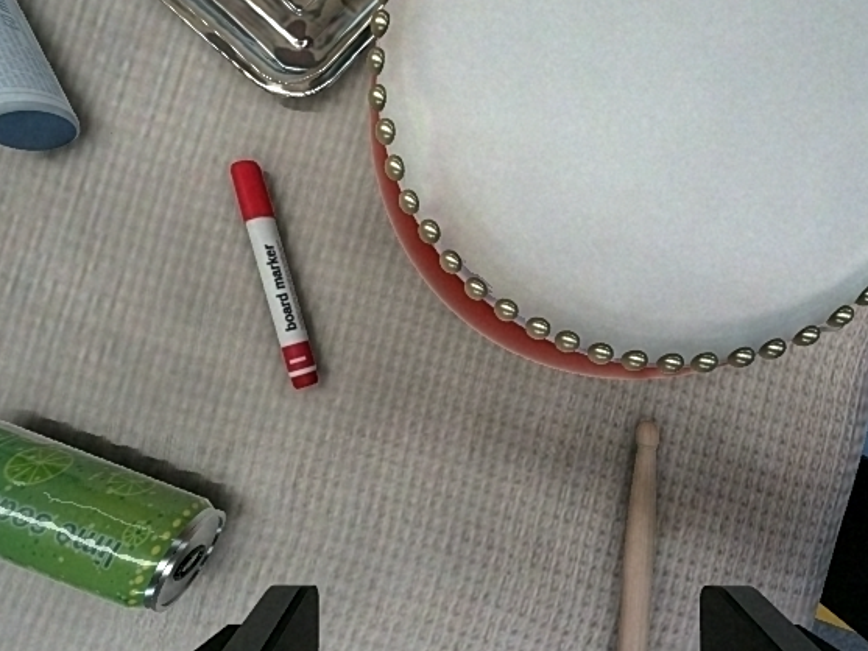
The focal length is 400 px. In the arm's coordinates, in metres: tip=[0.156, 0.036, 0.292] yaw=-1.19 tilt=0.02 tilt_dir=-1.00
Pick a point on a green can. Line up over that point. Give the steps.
Green can: pixel (88, 550)
Spot straight below the gripper: (472, 397)
Offset right in the image ~ -0.193 m
Offset up in the image ~ -0.063 m
Image right, in the arm's axes = (cos(yaw), sin(yaw)) = (cos(-1.19), sin(-1.19)) = (0.372, -0.928)
Image up, in the arm's axes = (-sin(yaw), cos(yaw)) = (0.928, 0.372)
Move = offset right * image right + offset up * image up = -0.193 * (0.372, -0.928) + (-0.063) * (0.928, 0.372) = (-0.130, 0.156) m
New position = tip + move = (0.156, 0.036) + (-0.130, 0.156) = (0.026, 0.192) m
Distance to move = sqrt((-0.130)**2 + 0.156**2) = 0.203 m
Already lined up (within 0.02 m)? 0.203 >= 0.02, so no
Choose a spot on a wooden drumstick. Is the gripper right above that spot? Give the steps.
Wooden drumstick: pixel (644, 545)
Spot straight below the gripper: (472, 397)
Offset right in the image ~ 0.103 m
Offset up in the image ~ -0.087 m
Image right, in the arm's axes = (cos(yaw), sin(yaw)) = (cos(-1.19), sin(-1.19)) = (0.372, -0.928)
Image up, in the arm's axes = (-sin(yaw), cos(yaw)) = (0.928, 0.372)
Move = offset right * image right + offset up * image up = 0.103 * (0.372, -0.928) + (-0.087) * (0.928, 0.372) = (-0.042, -0.128) m
New position = tip + move = (0.156, 0.036) + (-0.042, -0.128) = (0.114, -0.092) m
Distance to move = sqrt((-0.042)**2 + (-0.128)**2) = 0.135 m
Lined up (within 0.02 m)? 0.135 >= 0.02, so no
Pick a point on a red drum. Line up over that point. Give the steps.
Red drum: pixel (585, 50)
Spot straight below the gripper: (472, 397)
Offset right in the image ~ 0.034 m
Offset up in the image ~ 0.141 m
Image right, in the arm's axes = (cos(yaw), sin(yaw)) = (cos(-1.19), sin(-1.19)) = (0.372, -0.928)
Image up, in the arm's axes = (-sin(yaw), cos(yaw)) = (0.928, 0.372)
Move = offset right * image right + offset up * image up = 0.034 * (0.372, -0.928) + 0.141 * (0.928, 0.372) = (0.143, 0.021) m
New position = tip + move = (0.156, 0.036) + (0.143, 0.021) = (0.299, 0.057) m
Distance to move = sqrt(0.143**2 + 0.021**2) = 0.145 m
Already lined up (within 0.02 m)? 0.145 >= 0.02, so no
